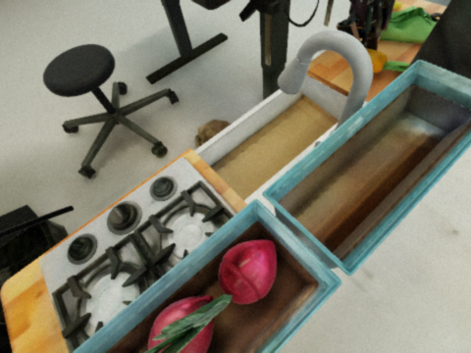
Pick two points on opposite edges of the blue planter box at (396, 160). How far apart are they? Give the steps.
Actual size ≈ 10.2 cm
Edges: (350, 117), (429, 190)
Size in the image = √((429 - 350)² + (190 - 117)²) = 108 px
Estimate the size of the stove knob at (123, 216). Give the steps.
Actual size ≈ 4.4 cm
Edges: (123, 203), (123, 230)
Size in the image = 230 - 203 = 27 px
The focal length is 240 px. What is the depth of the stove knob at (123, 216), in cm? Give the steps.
Depth = focal length · actual size / size in the image = 240 · 4.4 / 27 = 39.1 cm
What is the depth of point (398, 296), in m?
0.79
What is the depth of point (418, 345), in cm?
72.0
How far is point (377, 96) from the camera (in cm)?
27.0
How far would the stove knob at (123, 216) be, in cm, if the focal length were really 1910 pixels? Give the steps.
Depth = focal length · actual size / size in the image = 1910 · 4.4 / 27 = 311.3 cm
